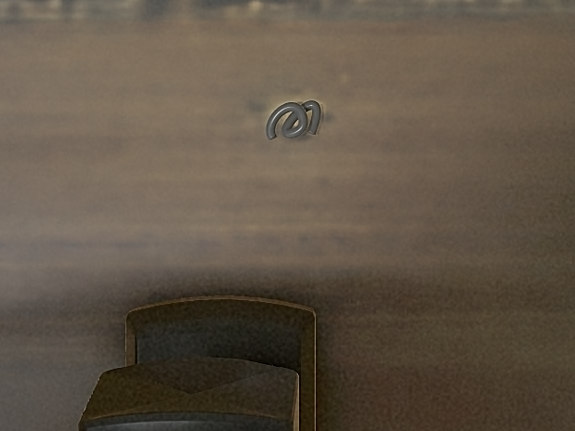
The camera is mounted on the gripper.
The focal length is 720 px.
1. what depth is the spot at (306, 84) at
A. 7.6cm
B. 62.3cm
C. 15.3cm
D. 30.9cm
C
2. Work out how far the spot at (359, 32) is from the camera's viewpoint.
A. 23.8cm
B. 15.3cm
B
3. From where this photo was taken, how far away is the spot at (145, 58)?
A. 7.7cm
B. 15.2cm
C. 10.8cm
B
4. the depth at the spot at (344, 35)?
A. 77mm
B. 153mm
B
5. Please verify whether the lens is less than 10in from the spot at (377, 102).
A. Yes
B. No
A
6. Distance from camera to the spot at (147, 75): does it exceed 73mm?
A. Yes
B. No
A
